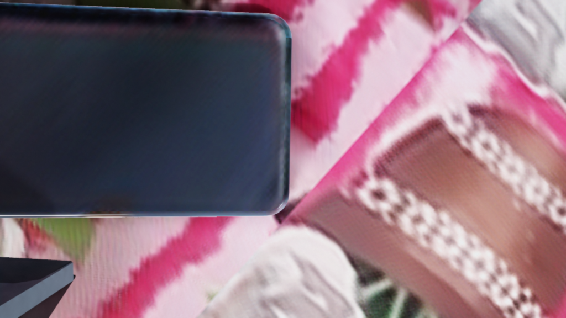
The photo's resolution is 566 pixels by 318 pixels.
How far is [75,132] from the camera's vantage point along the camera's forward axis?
0.158m

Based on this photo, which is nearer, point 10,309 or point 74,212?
point 10,309

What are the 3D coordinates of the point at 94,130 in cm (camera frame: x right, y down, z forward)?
(-6.9, -1.1, 15.9)

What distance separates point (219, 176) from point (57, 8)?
8.3 cm

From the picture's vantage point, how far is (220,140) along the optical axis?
6.45 inches

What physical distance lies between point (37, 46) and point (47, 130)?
0.030 m

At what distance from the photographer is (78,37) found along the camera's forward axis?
0.155 metres

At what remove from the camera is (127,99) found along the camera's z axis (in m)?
0.159

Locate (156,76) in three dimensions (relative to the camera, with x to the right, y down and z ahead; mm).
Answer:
(-46, -30, 159)

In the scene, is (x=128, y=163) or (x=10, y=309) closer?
(x=10, y=309)

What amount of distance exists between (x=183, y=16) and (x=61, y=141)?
0.064m

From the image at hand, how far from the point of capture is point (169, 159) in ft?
0.533

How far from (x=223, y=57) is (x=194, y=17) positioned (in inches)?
0.69

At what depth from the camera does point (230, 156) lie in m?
0.165

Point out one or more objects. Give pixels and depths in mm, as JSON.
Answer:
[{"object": "black smartphone", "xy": [67, 152], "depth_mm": 158}]

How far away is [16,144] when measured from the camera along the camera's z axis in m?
0.156

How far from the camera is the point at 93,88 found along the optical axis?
0.157 metres

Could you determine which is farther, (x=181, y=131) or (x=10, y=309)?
(x=181, y=131)
